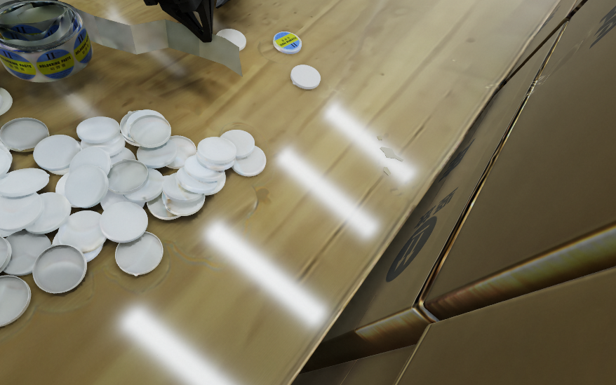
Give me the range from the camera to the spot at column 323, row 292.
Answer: The depth is 475 millimeters.
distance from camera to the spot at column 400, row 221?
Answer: Roughly 556 millimeters from the viewpoint.
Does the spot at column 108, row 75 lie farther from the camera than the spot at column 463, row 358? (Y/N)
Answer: Y.
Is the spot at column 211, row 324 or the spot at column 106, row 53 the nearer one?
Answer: Looks like the spot at column 211, row 324.
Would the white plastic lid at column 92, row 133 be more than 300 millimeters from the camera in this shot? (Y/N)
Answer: Y.
